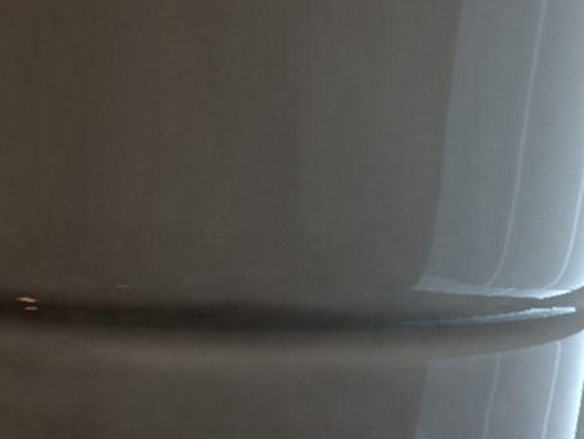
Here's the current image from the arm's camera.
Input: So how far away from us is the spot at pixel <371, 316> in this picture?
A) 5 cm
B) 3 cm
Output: A)
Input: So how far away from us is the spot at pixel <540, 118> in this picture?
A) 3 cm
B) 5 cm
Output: B)
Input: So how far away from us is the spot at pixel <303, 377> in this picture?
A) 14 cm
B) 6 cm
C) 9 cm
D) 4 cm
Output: D)
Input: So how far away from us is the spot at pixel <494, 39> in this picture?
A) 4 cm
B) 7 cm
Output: A)
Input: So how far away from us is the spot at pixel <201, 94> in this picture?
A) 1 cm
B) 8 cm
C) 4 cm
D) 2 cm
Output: C)
